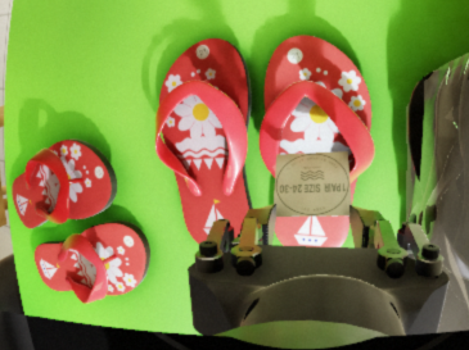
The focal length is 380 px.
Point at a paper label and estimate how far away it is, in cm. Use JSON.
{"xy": [296, 189], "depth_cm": 24.6}
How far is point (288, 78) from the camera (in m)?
0.27
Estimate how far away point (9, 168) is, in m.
0.37
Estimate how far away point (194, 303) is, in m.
0.13
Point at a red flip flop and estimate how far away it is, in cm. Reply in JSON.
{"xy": [85, 263], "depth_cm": 36.2}
